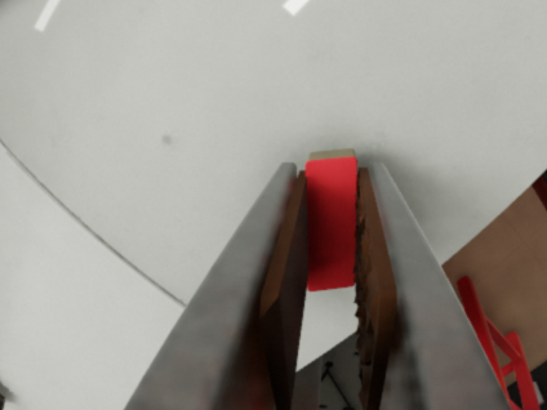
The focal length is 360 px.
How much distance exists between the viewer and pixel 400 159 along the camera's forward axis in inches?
3.60

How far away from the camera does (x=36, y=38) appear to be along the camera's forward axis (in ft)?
0.307

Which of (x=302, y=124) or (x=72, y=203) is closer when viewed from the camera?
(x=302, y=124)

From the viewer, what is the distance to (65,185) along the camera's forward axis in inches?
4.44

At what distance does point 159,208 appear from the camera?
110 mm

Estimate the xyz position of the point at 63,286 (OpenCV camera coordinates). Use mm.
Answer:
(-87, 34, 131)

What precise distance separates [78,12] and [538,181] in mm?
436

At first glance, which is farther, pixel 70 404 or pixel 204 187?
pixel 70 404

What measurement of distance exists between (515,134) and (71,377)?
22.2 centimetres

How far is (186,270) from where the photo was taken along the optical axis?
0.117 m

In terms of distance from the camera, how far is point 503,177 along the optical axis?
0.289 ft

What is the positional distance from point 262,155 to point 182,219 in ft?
0.108

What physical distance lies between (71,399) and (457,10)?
25.2 centimetres

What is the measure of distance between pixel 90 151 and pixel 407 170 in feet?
0.313

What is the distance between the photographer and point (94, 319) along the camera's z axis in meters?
0.135

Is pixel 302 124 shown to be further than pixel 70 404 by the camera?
No

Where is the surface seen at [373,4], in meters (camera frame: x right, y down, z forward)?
(0.023, -0.049, 0.077)

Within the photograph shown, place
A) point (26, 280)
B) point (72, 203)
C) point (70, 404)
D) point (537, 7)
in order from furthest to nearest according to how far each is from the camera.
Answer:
point (70, 404) → point (26, 280) → point (72, 203) → point (537, 7)

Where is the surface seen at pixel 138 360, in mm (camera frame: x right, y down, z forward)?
(-59, 66, 141)

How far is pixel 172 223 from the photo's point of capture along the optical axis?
0.111 m

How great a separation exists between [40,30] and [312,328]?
13.5 centimetres

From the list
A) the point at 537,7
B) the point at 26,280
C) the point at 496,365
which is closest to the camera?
the point at 537,7

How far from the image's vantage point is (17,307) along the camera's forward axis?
146mm
